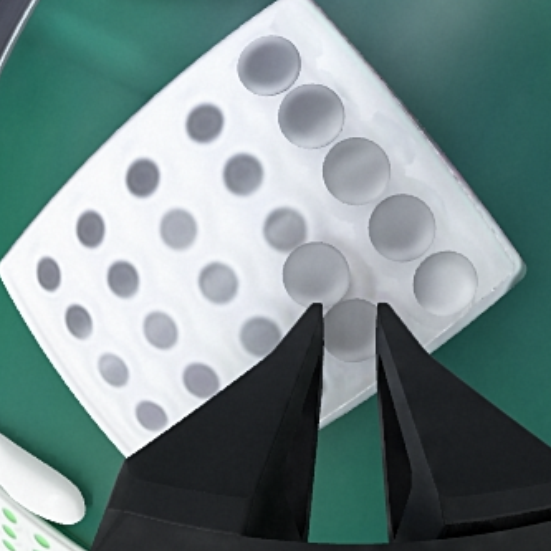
(1) What's the distance to the white tray located at (144, 240) from the camera position? (in mm) Answer in JSON.
Solution: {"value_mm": 128}
(2) What's the distance to the spot at (68, 199) from the camera position? (in mm) Answer in JSON.
Solution: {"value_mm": 132}
(3) What's the distance to the round grey disc located at (353, 343) from the camera position? (in mm) Answer in JSON.
Solution: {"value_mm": 119}
(4) What's the distance to the spot at (114, 268) from the camera position? (in mm) Answer in JSON.
Solution: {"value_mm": 132}
(5) What's the distance to the spot at (290, 487) from the camera position? (in mm) Answer in JSON.
Solution: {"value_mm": 91}
(6) What's the distance to the spot at (234, 40) from the camera position? (in mm) Answer in JSON.
Solution: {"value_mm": 114}
